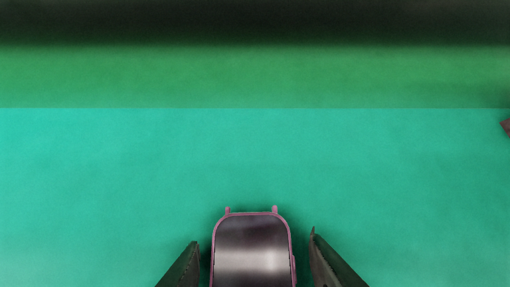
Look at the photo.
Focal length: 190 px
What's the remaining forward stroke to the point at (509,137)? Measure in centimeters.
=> I'd say 4.7 cm.
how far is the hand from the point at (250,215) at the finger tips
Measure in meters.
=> Looks like 0.016 m.
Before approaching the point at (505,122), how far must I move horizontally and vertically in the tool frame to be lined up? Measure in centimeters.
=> Go 16.9 cm right and 4.4 cm up.
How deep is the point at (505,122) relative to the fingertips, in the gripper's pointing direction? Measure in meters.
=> Approx. 0.052 m.
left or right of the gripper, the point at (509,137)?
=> I'd say right.
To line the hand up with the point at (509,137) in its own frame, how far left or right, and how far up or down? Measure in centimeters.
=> It's 16.9 cm right and 3.6 cm up in the gripper's frame.
